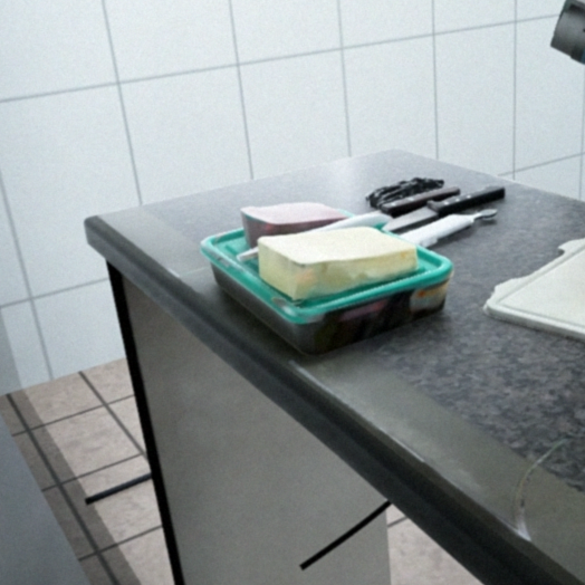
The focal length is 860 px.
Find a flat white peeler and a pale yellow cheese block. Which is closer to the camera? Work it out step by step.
Flat white peeler: pixel (434, 237), depth ≈ 106.2 cm
Pale yellow cheese block: pixel (278, 259), depth ≈ 82.7 cm
Depths: 82.7 < 106.2
Closer to the camera: pale yellow cheese block
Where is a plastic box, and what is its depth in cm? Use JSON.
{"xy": [376, 319], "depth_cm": 83.4}
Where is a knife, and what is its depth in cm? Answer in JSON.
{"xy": [483, 199], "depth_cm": 119.4}
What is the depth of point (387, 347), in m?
0.824
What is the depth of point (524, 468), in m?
0.633
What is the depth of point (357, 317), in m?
0.818
